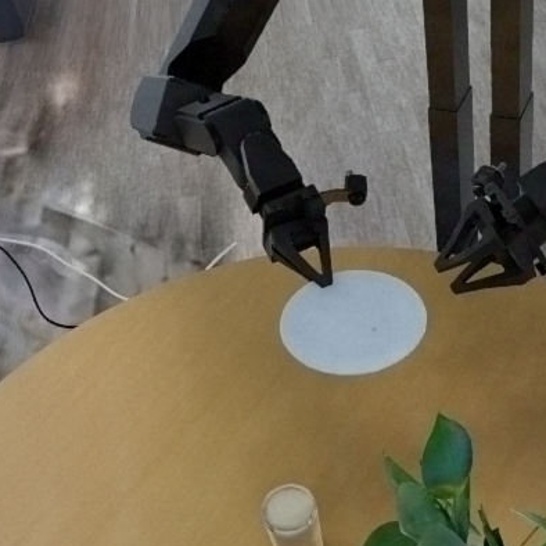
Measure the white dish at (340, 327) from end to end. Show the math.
Actual size ≈ 15.8 cm
Opposite edges: (279, 322), (426, 322)
Size in the image = 426 - 279 = 147 px
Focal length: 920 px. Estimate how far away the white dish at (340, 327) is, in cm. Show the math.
Distance = focal length × actual size / size in the image = 920 × 15.8 / 147 = 98.9 cm
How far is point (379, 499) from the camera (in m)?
1.012
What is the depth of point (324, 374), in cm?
115.6
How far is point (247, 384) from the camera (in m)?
1.161
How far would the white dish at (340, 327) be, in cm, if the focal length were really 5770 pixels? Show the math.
Distance = focal length × actual size / size in the image = 5770 × 15.8 / 147 = 620.2 cm
